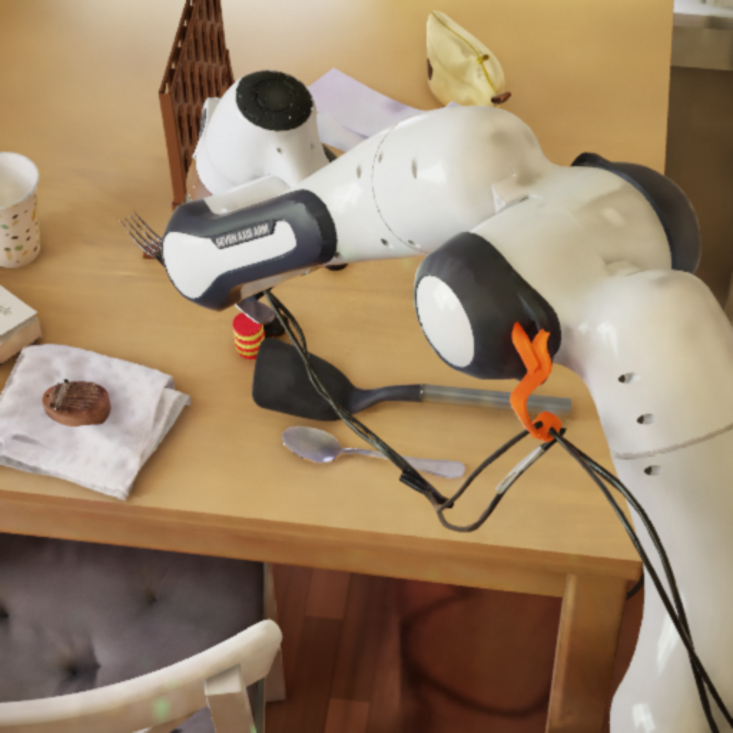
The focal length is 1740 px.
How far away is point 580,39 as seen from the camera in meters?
2.224

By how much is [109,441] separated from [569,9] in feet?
2.932

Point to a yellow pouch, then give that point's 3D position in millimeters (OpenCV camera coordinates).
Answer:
(447, 46), at (100, -394, 2140)

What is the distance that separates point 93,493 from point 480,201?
2.285 ft

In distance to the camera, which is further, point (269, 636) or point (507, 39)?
point (507, 39)

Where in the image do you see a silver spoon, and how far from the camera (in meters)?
(318, 447), 1.811 meters

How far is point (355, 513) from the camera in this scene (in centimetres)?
176.1

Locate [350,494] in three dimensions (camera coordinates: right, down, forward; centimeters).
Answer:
(-1.7, 13.1, 177.6)

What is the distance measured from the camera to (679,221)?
4.030 ft

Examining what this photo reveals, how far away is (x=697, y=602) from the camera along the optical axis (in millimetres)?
1148

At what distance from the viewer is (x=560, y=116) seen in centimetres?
213.2

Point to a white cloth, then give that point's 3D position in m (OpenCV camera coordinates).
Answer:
[37, 434], at (-0.339, 0.070, 1.794)

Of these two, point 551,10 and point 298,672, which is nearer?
point 551,10

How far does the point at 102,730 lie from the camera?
1.502m

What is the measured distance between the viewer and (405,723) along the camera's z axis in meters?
2.436

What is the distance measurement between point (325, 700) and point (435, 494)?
3.481ft

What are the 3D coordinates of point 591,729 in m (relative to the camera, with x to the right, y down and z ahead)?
(0.261, 0.420, 2.014)

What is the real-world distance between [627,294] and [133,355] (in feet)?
2.846

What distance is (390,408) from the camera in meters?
1.846

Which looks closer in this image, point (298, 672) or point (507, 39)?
point (507, 39)
